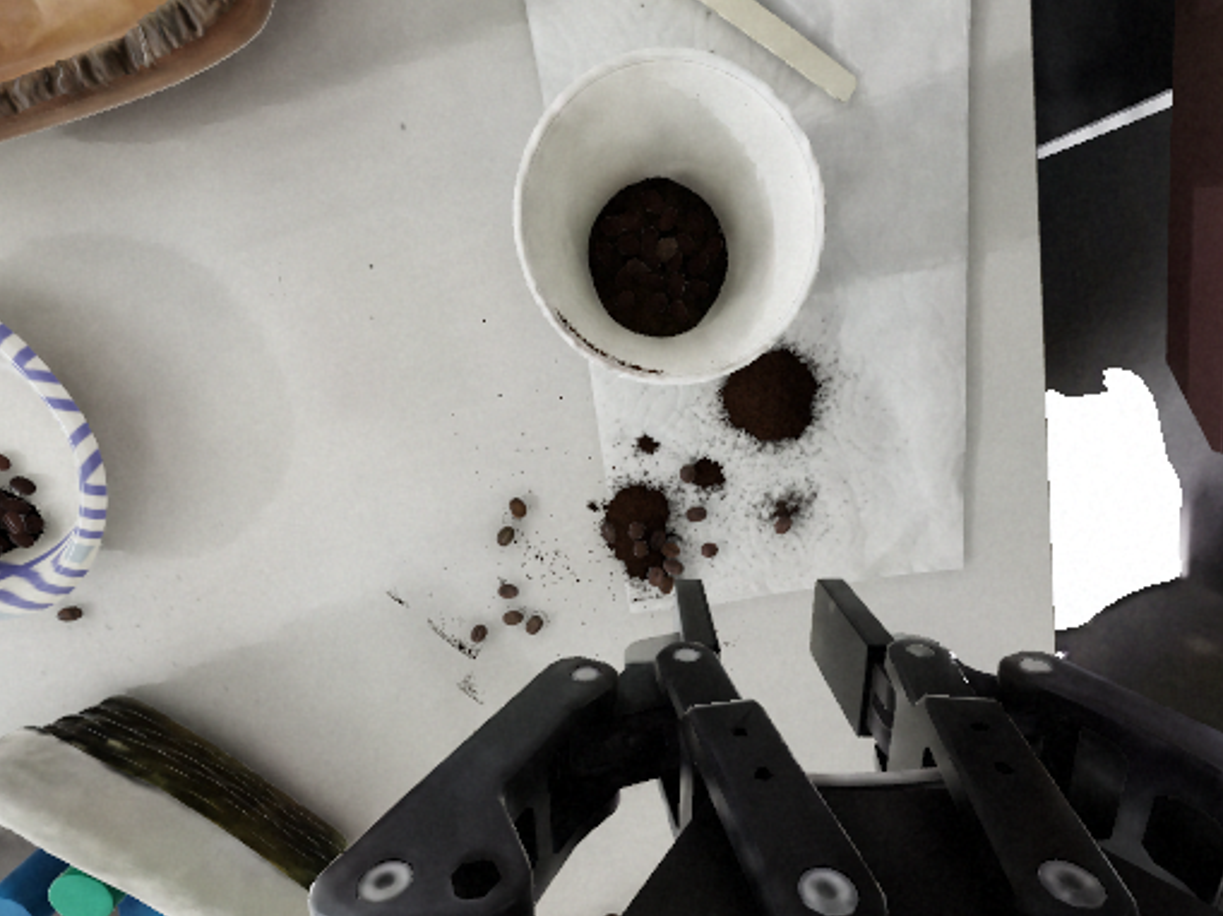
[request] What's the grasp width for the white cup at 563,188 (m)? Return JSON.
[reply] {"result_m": 0.088}
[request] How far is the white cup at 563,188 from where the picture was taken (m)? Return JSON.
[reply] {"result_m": 0.218}
